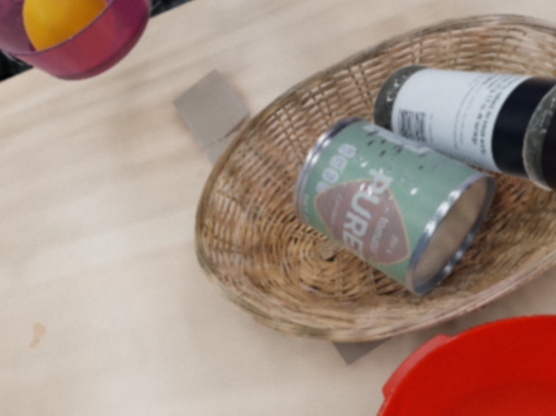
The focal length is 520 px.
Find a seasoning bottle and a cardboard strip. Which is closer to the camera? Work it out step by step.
Seasoning bottle: pixel (484, 127), depth ≈ 23.6 cm
Cardboard strip: pixel (210, 104), depth ≈ 39.4 cm
Comparison: 23.6 < 39.4
Closer to the camera: seasoning bottle
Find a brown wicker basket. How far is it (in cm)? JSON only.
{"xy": [293, 314], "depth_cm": 27.4}
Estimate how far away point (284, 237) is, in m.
0.329
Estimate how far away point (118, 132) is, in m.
0.433
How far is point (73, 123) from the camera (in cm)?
45.9
